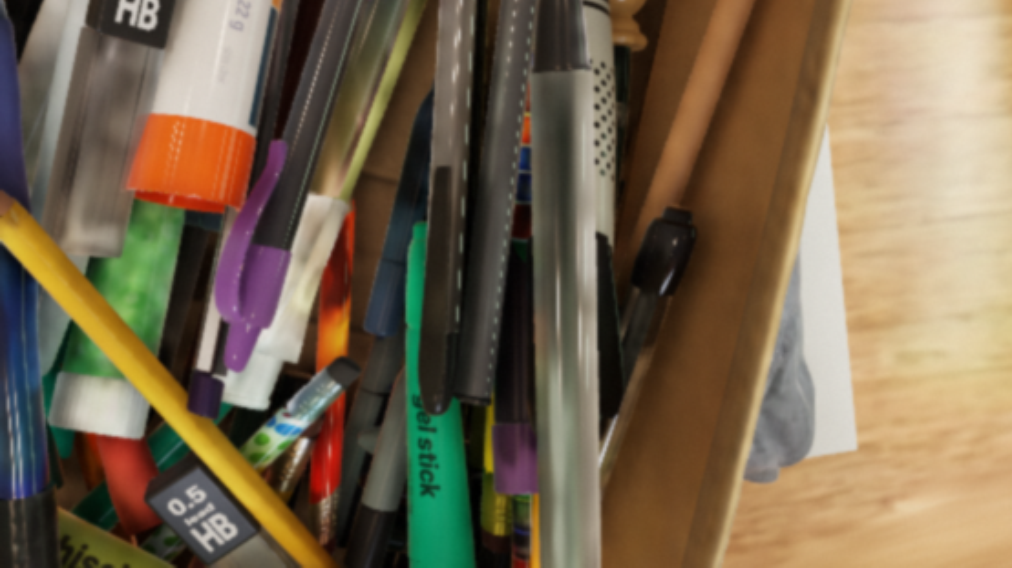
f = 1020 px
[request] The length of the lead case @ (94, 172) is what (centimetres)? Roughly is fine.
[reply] approximately 5 cm
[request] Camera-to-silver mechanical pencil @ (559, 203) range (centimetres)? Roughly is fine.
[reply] approximately 14 cm
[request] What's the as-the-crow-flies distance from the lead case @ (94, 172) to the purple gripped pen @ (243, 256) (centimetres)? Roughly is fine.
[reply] approximately 3 cm
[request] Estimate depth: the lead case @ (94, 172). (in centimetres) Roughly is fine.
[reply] approximately 21 cm
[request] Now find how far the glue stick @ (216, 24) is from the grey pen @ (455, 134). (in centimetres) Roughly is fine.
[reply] approximately 6 cm
